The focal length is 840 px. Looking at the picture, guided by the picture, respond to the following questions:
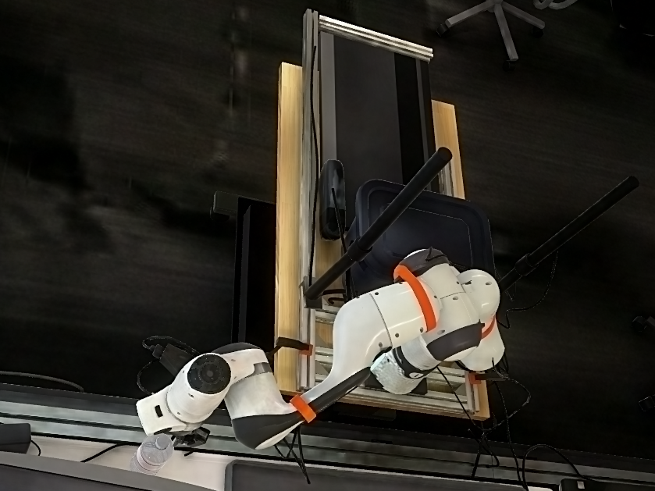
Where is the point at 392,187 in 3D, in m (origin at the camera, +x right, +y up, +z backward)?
(0.170, 0.151, -2.211)

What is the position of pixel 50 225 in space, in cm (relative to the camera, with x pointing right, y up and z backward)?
(-94.5, 6.9, -285.6)

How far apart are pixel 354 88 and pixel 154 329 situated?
1.03 m

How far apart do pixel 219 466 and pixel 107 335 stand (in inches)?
38.66

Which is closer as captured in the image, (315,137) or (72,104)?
(315,137)

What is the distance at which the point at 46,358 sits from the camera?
262.9 centimetres

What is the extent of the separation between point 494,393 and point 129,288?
1.43 metres

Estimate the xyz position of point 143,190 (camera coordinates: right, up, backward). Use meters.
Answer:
(-0.672, 0.199, -3.065)

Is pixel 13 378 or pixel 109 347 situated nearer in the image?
pixel 13 378

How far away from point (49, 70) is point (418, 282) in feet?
7.17

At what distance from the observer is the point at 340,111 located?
257.6 centimetres

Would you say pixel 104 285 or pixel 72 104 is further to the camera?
pixel 72 104

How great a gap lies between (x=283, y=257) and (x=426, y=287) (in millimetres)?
829

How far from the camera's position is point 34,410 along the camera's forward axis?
1.94m

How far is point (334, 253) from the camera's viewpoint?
2336 millimetres

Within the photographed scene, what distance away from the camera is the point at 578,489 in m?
2.22

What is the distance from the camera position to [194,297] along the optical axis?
9.629 ft

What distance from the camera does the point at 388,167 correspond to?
8.341 feet

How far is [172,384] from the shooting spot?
57.75 inches

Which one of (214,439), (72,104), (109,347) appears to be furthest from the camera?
(72,104)

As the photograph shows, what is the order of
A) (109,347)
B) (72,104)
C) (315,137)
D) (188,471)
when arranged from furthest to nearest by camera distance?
(72,104) > (109,347) > (315,137) > (188,471)

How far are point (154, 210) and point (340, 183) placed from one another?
956mm

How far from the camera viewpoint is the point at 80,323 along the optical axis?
272.7 centimetres
